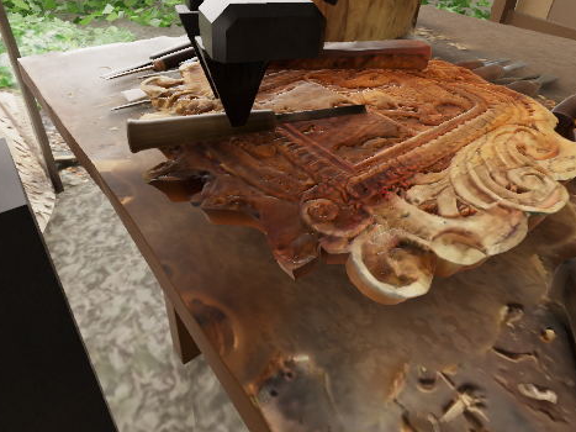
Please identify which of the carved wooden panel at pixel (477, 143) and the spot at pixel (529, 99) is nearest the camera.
The carved wooden panel at pixel (477, 143)
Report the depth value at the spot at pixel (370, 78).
419 mm
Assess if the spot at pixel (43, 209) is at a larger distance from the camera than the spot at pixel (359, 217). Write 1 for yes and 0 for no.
1
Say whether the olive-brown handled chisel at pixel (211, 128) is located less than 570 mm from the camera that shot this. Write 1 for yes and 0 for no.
1
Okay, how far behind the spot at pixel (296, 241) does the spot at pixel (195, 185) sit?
40 mm
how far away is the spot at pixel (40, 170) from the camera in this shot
1616 mm
